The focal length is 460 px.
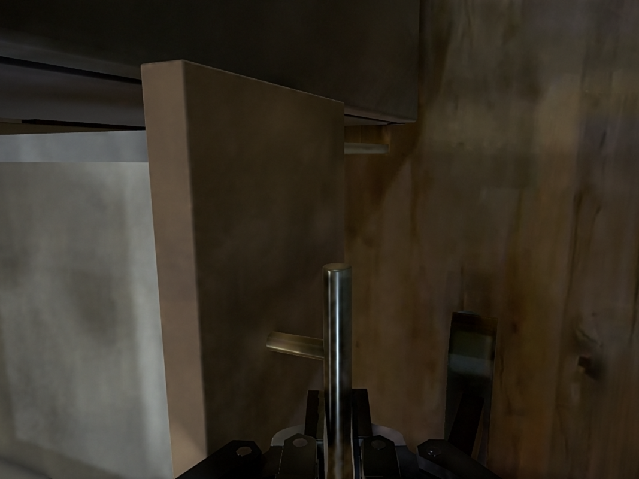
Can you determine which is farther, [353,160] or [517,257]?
[353,160]

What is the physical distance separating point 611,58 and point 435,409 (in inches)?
29.78

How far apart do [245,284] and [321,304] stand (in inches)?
3.03

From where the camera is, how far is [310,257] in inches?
9.24

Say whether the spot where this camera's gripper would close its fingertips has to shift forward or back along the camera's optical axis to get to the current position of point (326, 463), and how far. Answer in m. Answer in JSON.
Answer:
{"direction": "back", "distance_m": 0.028}

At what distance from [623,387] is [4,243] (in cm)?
97.0

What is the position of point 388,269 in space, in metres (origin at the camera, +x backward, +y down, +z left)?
(-0.984, 0.065, -0.151)

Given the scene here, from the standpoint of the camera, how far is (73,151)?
194mm

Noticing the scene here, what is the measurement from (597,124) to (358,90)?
48.5cm

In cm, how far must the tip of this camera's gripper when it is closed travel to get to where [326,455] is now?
2.9

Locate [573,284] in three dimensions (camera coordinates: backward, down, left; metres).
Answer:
(-0.835, 0.084, -0.473)

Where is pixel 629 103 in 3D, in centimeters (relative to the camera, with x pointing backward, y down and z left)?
(-75.2, -22.9, -52.3)

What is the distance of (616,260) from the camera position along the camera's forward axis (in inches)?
31.43

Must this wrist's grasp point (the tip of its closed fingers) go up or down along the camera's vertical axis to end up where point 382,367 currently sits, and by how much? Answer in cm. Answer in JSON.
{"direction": "down", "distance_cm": 21.4}

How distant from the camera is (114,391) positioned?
0.338m

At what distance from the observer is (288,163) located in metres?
0.207

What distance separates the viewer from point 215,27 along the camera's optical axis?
0.313 meters

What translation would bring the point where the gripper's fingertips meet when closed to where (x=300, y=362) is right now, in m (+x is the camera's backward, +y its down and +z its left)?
(-0.030, -0.013, 0.018)

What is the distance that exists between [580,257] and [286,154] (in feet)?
2.603

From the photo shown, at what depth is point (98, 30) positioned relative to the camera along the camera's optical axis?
0.234 m

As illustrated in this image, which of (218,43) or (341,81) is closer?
(218,43)

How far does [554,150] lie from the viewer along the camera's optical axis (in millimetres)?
811

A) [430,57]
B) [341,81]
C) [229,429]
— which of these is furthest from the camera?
[430,57]

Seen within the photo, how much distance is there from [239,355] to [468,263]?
79.9 centimetres

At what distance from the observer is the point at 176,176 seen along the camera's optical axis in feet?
0.500

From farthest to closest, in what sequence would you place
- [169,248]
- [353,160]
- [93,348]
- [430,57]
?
[353,160], [430,57], [93,348], [169,248]
